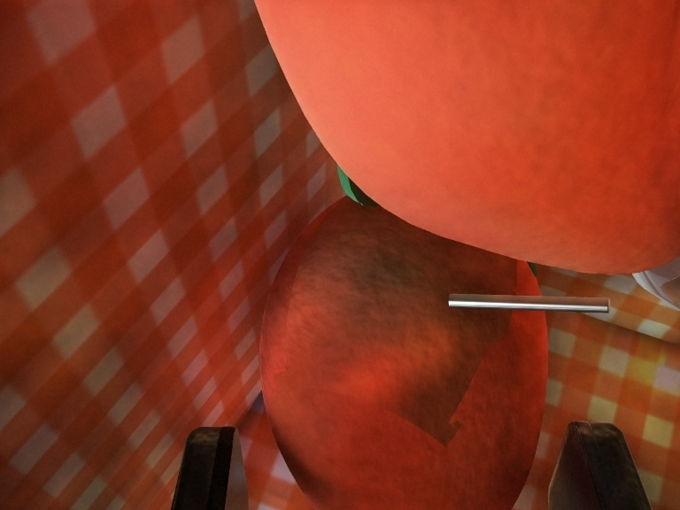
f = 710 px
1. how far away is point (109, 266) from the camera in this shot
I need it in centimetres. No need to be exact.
7 cm
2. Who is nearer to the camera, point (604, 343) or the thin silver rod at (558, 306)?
the thin silver rod at (558, 306)
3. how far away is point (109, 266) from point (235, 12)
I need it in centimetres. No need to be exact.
3 cm
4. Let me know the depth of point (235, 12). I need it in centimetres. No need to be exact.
7 cm
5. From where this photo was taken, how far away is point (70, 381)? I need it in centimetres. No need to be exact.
8 cm
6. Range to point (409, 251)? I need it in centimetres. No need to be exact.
9 cm
